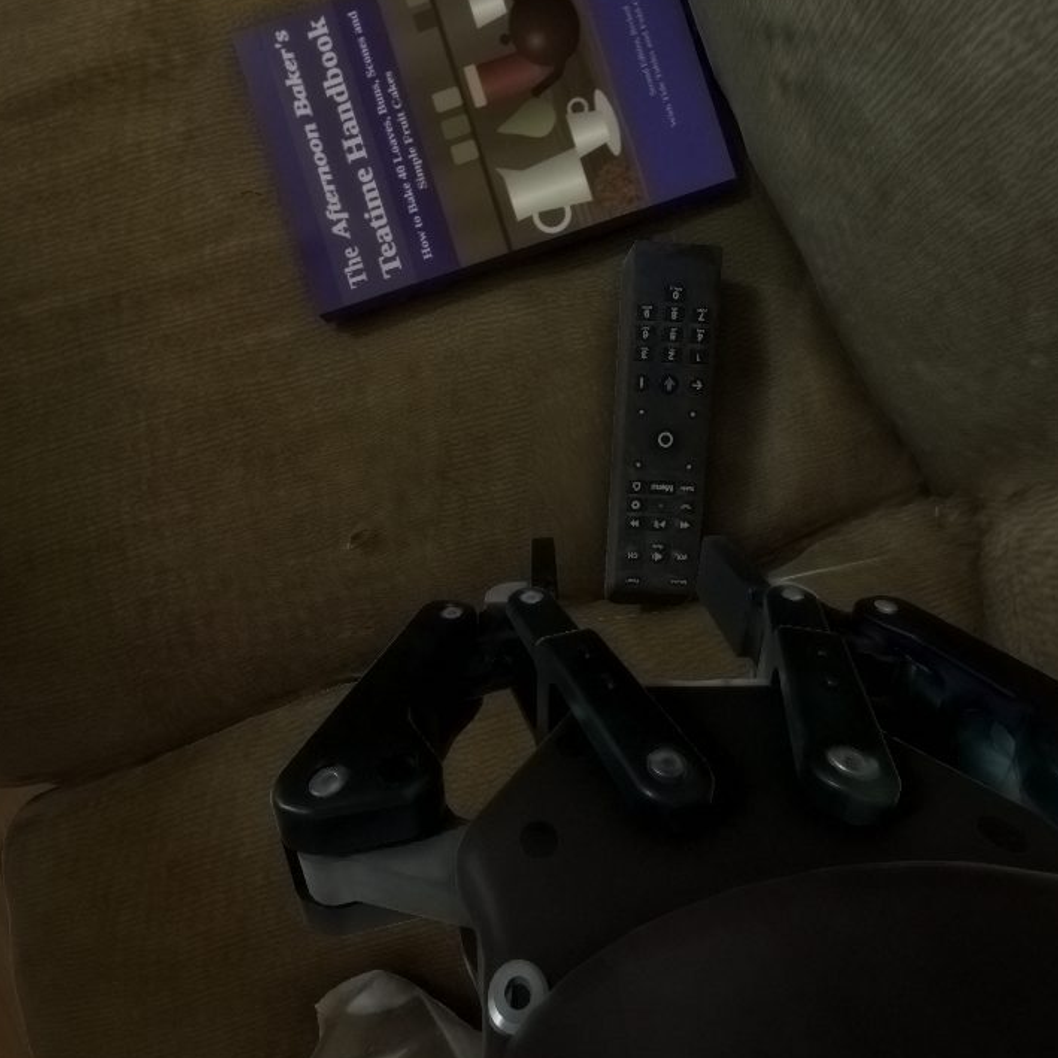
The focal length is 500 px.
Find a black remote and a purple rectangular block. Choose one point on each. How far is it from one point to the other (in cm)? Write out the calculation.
Black remote: pixel (670, 499), depth ~ 25.4 cm
Purple rectangular block: pixel (437, 102), depth ~ 26.2 cm
Gap in the image plane ~ 23.9 cm
Depth gap = 26.2 - 25.4 = 0.8 cm
Total distance = sqrt(gap in the image plane**2 + depth gap**2) = sqrt(23.9**2 + 0.8**2) = 23.9 cm
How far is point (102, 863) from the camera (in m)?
0.290
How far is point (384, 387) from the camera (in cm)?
27.7
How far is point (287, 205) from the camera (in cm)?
26.5
